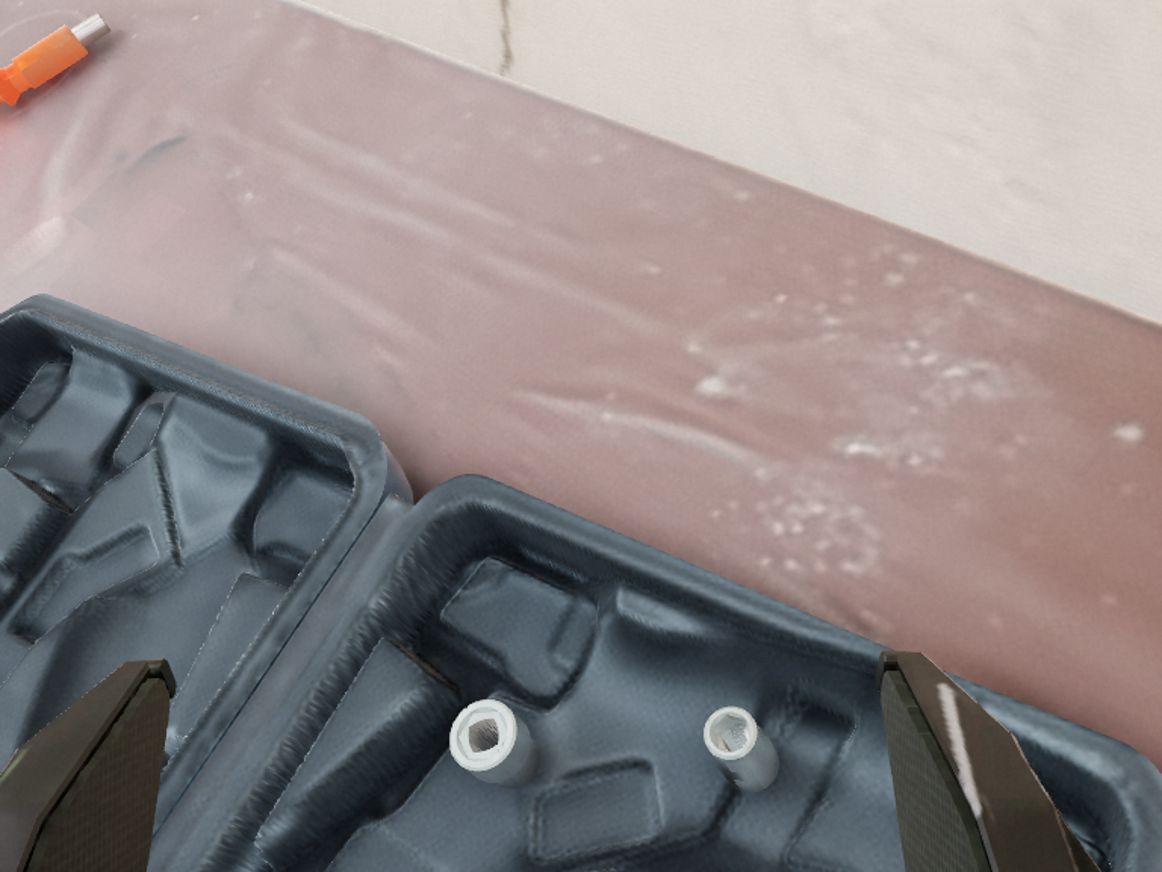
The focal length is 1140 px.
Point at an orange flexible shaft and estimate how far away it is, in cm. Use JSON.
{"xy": [70, 43], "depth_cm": 51.0}
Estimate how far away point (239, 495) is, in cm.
33.6
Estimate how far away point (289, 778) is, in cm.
27.6
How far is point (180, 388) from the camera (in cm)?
35.4
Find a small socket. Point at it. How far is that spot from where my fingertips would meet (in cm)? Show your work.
Where the fingertips would meet: pixel (530, 671), depth ≈ 13.6 cm
Small socket: pixel (748, 757), depth ≈ 23.4 cm
Forward = object depth - fingertip depth = 23.4 - 13.6 = 9.8 cm
Right of the fingertips ≈ 4.0 cm
Down from the fingertips ≈ 3.8 cm
Distance = sqrt(forward^2 + right^2 + down^2) = sqrt(9.8^2 + 4.0^2 + 3.8^2) = 11.2 cm
